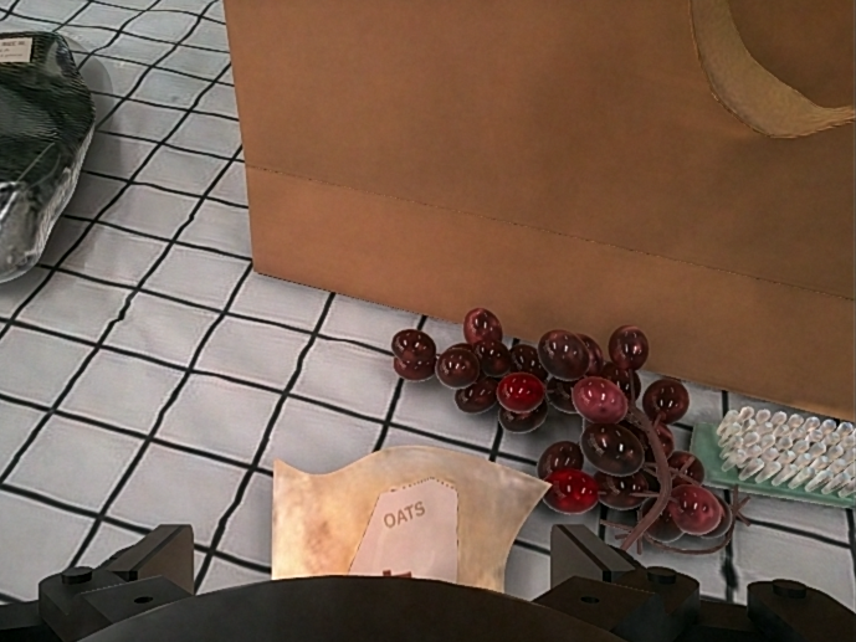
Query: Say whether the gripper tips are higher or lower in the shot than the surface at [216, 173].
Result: lower
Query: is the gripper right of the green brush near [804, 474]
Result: nope
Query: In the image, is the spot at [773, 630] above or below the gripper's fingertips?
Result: below
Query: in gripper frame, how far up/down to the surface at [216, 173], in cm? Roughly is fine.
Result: up: 16cm
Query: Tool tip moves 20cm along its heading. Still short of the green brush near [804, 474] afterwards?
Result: nope
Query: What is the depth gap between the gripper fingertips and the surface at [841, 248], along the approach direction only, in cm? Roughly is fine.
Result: about 8cm
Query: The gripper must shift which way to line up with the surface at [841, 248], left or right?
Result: right
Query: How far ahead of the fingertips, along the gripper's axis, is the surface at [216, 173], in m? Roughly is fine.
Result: about 0.24m
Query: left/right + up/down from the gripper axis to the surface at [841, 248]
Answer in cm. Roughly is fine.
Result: right: 17cm / up: 9cm
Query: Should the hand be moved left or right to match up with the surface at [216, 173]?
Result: left
